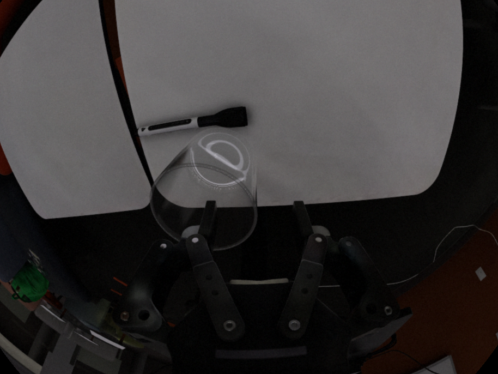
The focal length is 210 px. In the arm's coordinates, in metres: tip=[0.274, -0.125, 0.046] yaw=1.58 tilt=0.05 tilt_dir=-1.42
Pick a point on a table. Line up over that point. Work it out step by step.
Table: at (64, 110)
Going straight down, the gripper lands at: (255, 179)
Offset right in the image: about -0.258 m
Offset up in the image: about 0.083 m
Image right, in the arm's axes = (cos(yaw), sin(yaw)) = (cos(1.58), sin(1.58)) = (-0.009, 1.000)
Image up, in the arm's axes = (-sin(yaw), cos(yaw)) = (-1.000, -0.009)
Move = offset right * image right + offset up * image up = -0.258 * (-0.009, 1.000) + 0.083 * (-1.000, -0.009) = (-0.081, -0.259) m
New position = tip + move = (0.274, -0.125) + (-0.081, -0.259) = (0.193, -0.384) m
Distance to move = sqrt((-0.081)^2 + (-0.259)^2) = 0.271 m
Lined up to begin with (within 0.02 m)? 0.271 >= 0.02, so no
